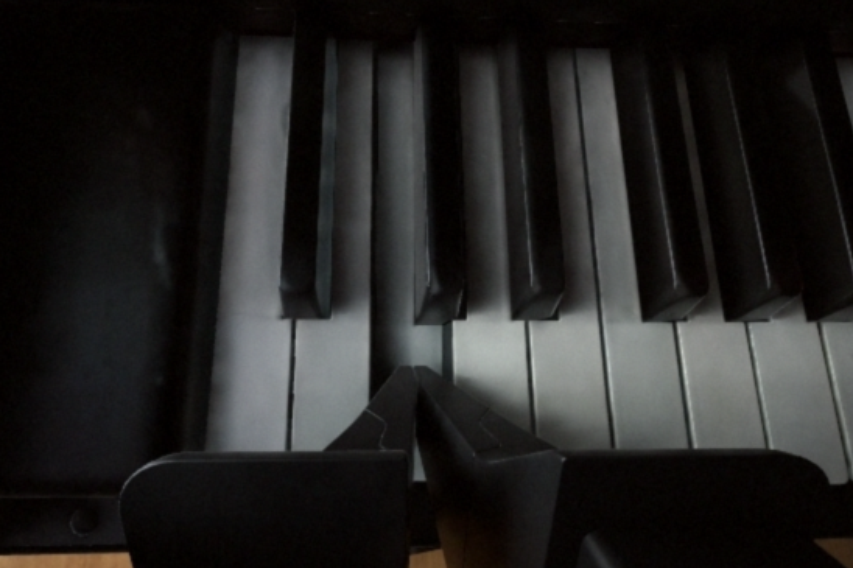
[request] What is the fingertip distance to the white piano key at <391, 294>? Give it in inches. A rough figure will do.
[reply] 1 inch
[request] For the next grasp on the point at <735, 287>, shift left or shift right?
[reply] right
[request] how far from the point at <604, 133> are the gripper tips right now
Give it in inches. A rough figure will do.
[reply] 4 inches
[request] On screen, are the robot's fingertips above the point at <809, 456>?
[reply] yes
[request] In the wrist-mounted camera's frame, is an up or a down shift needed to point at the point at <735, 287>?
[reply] up
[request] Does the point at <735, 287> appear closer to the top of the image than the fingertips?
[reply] yes
